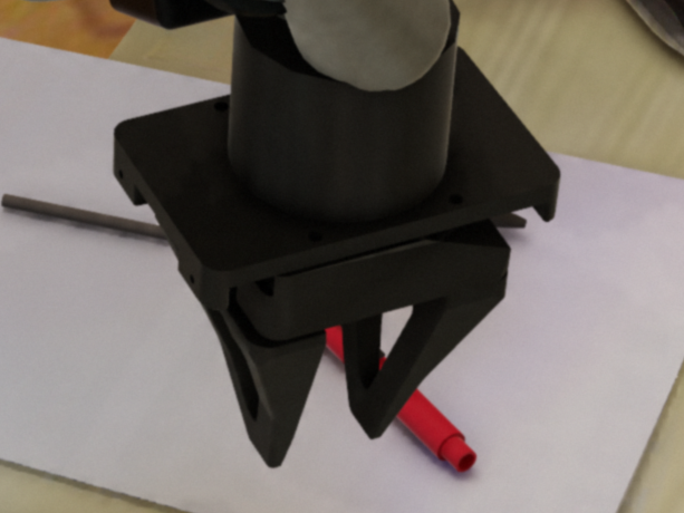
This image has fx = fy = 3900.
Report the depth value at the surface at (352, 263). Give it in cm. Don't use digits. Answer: Ninety-nine centimetres.
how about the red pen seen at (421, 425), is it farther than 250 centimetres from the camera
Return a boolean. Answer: False
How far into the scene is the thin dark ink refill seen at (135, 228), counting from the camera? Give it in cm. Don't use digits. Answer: One hundred twenty-eight centimetres.
